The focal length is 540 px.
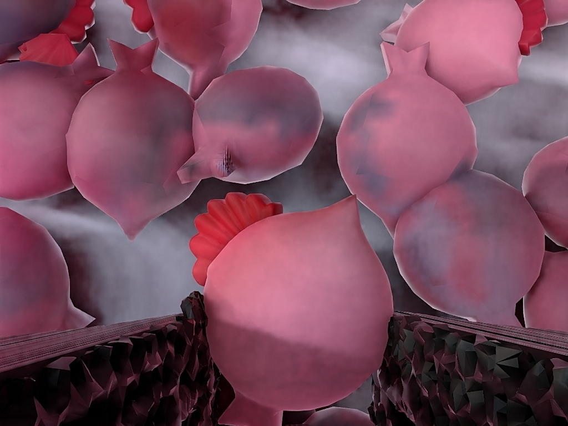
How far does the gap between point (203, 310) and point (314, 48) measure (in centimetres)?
9.8

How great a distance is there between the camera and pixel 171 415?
62 mm

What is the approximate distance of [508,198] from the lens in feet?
0.36

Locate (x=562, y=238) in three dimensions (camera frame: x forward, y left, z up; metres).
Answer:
(0.118, -0.060, -0.006)

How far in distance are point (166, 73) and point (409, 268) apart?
0.285ft

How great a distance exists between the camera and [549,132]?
15.3 centimetres

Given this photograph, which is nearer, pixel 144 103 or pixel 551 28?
pixel 144 103

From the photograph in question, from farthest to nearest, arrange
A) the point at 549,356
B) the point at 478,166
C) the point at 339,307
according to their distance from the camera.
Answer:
the point at 478,166
the point at 339,307
the point at 549,356

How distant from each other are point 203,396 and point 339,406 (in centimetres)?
5.6

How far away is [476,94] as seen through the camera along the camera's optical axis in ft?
0.41

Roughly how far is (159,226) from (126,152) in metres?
0.04

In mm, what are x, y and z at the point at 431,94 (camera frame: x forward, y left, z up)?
(115, -31, 25)

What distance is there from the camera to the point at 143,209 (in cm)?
11.5

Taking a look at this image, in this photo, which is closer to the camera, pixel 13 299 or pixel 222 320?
pixel 222 320

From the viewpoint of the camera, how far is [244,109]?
4.31 inches

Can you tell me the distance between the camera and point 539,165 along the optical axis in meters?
0.12

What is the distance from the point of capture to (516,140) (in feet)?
0.50
